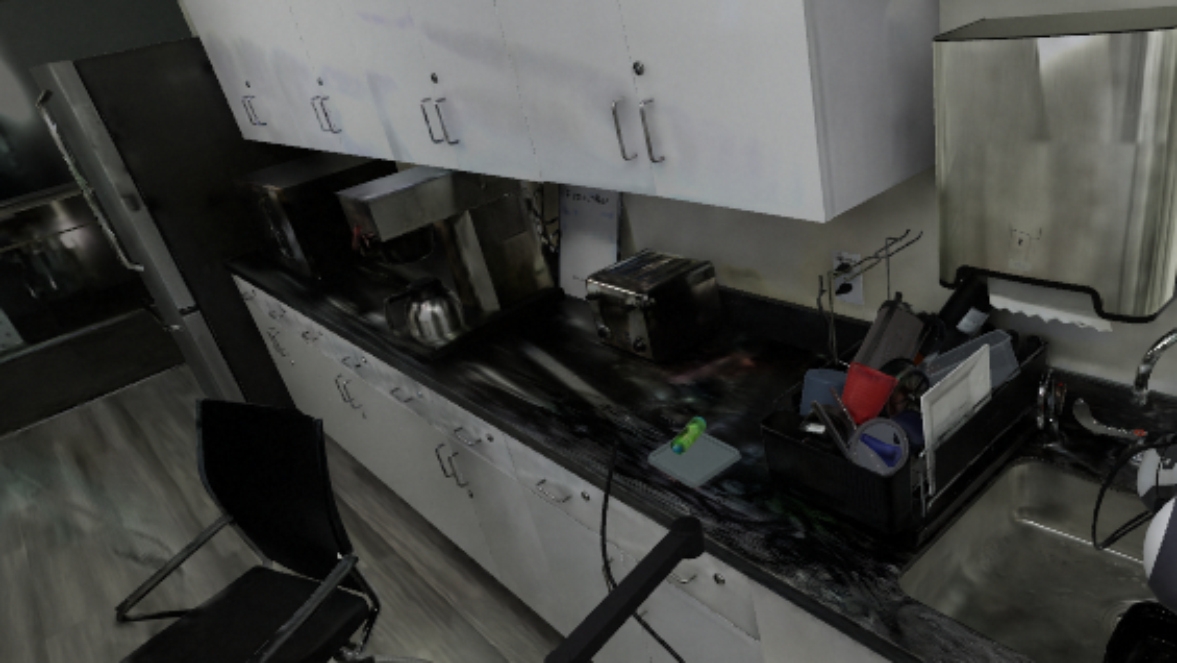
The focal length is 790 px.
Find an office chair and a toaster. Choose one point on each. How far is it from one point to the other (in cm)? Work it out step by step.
Office chair: at (271, 457), depth ≈ 187.4 cm
Toaster: at (628, 305), depth ≈ 183.8 cm
Gap across the image ≈ 92.0 cm
Depth gap = 187.4 − 183.8 = 3.6 cm
Straight-line distance = √(gap across the image² + depth gap²) = √(92.0² + 3.6²) = 92.1 cm
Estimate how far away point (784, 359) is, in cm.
180.7
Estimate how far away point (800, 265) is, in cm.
175.0
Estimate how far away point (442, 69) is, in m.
1.858
